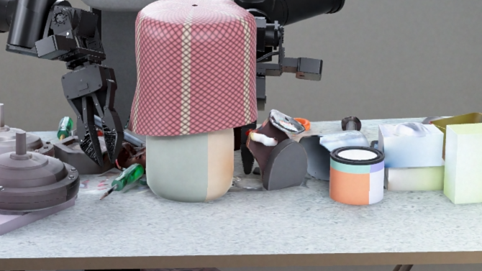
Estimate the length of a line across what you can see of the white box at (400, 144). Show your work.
True size ≈ 11.5 cm
Endpoints: (377, 145), (443, 143)
Size in pixels = sqrt((443 - 377)^2 + (145 - 143)^2) = 66 px
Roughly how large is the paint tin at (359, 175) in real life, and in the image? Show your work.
True size ≈ 9.2 cm
Endpoints: (330, 174), (384, 176)
Size in pixels = sqrt((384 - 330)^2 + (176 - 174)^2) = 54 px
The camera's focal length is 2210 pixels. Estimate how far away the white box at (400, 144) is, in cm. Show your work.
Depth = focal length * true size / size in pixels = 2210 * 11.5 / 66 = 385.1 cm
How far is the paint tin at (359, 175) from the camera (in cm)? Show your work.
Depth = focal length * true size / size in pixels = 2210 * 9.2 / 54 = 376.5 cm
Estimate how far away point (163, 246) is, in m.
3.612
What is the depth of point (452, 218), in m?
3.746
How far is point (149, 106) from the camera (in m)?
3.787
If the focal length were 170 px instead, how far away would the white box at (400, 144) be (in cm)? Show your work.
Depth = focal length * true size / size in pixels = 170 * 11.5 / 66 = 29.6 cm
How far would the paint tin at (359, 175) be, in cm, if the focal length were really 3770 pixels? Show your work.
Depth = focal length * true size / size in pixels = 3770 * 9.2 / 54 = 642.3 cm
